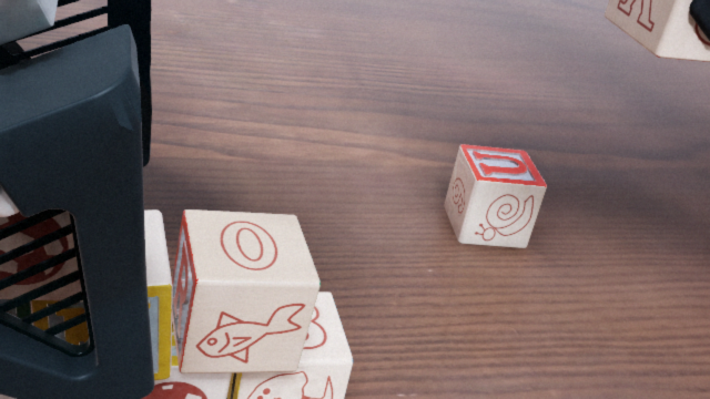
The Euclidean distance from the white block near column 226, row 294 to the spot at pixel column 166, row 43 measures 28.4 centimetres.
From the spot at pixel column 81, row 126 to the spot at pixel column 556, row 174 it is 32.2 centimetres.
Straight-line distance, the spot at pixel column 73, row 263 to the spot at pixel column 494, row 330: 16.4 centimetres.
The picture puts the white block near column 226, row 294 at a depth of 19.3 centimetres.
